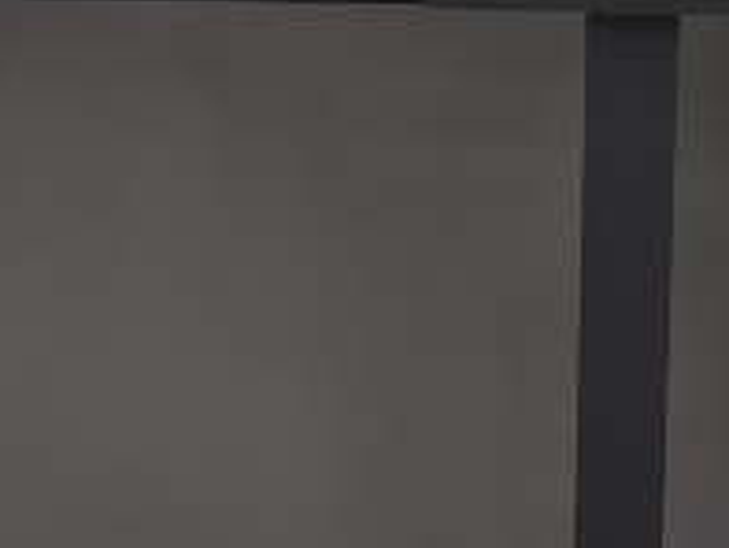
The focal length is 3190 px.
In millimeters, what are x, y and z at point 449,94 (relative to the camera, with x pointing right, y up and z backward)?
(70, 147, -2620)

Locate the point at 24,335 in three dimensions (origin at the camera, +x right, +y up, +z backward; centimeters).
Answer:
(-28.4, -5.1, -269.1)

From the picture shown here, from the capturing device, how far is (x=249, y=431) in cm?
270.9

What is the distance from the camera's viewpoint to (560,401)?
2.692 meters

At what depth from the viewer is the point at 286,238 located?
8.726 ft

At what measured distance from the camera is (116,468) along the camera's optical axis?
2723mm

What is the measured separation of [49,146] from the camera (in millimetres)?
2644

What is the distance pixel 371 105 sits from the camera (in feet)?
8.612

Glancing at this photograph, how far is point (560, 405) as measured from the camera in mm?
2693

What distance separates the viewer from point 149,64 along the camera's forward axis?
2622 mm

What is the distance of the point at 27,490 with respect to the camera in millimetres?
2731
